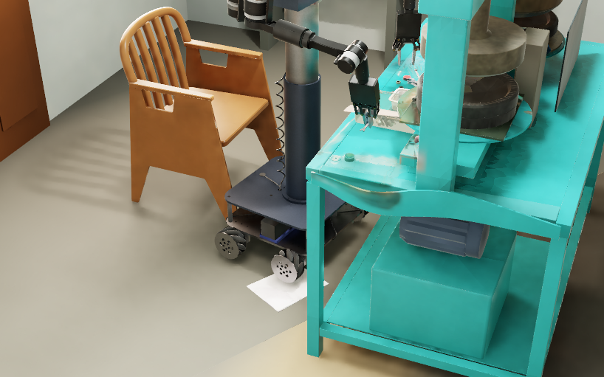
Is the brown chair at 226,107 or is the point at 119,336 the farther one from the camera?
The brown chair at 226,107
Find the distance between the point at 461,100 and the brown chair at 226,107. Round it. Write numbers in words.
One hundred ninety centimetres
Give the depth of the point at 179,52 relative to the camera. Round it. Write numbers in words.
Four hundred fifty-two centimetres
